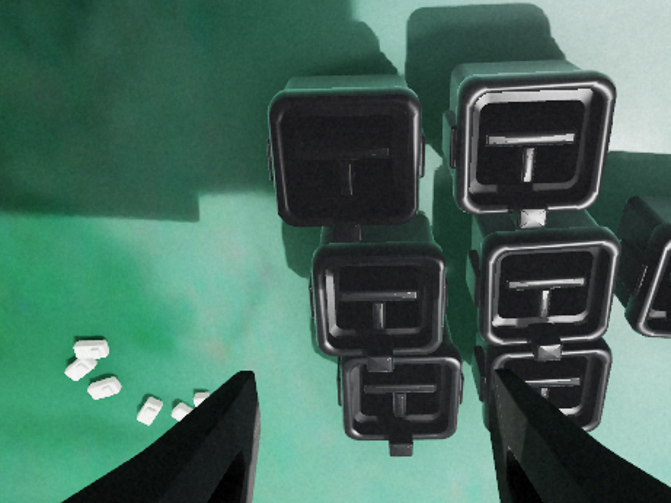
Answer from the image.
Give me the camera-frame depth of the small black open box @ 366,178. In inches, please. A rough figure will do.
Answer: I'd estimate 5 inches.
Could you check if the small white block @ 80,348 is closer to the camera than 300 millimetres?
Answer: yes
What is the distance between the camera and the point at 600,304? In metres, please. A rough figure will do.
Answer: Approximately 0.13 metres.
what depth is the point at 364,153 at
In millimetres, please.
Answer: I'd estimate 119 millimetres.
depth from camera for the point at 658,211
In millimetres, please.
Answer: I'd estimate 134 millimetres.
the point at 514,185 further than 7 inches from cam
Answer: no
